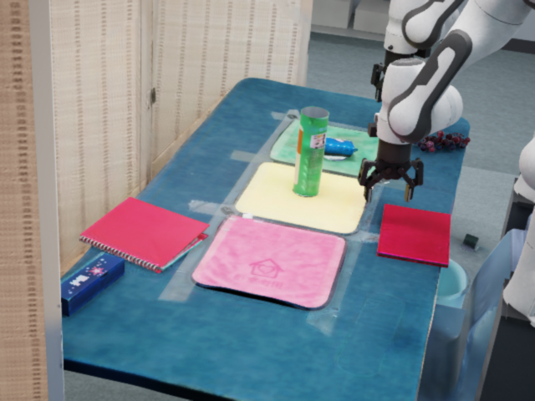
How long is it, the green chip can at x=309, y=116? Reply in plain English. Approximately 0.2 m.
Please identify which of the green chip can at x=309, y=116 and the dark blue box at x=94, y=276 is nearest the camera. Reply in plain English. The dark blue box is closest.
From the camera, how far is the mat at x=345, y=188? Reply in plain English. Maybe 2.1 m.
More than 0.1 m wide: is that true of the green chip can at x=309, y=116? No.
